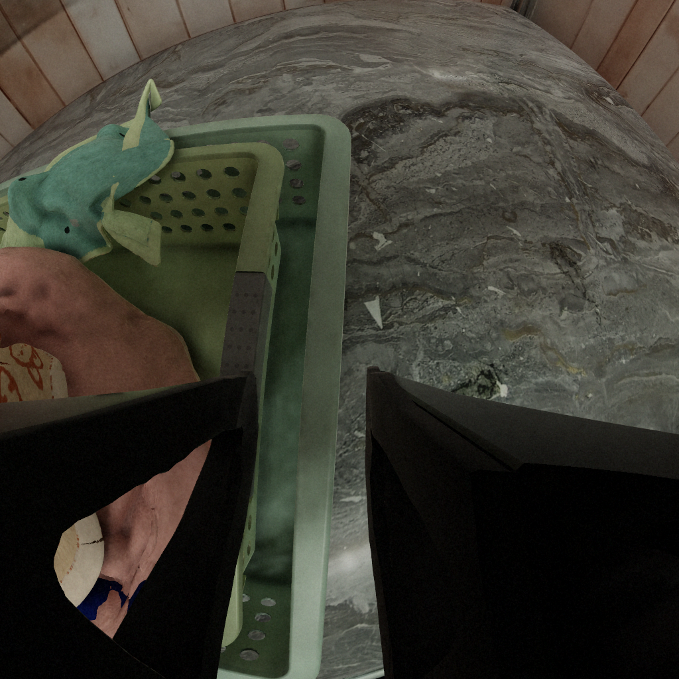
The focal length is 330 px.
the spot at [149, 402] camera depth: 1.2 inches
sensor-to-spot at [473, 77] distance: 10.3 inches
distance camera to the spot at [156, 380]: 5.7 inches
the spot at [599, 282] depth: 8.0 inches
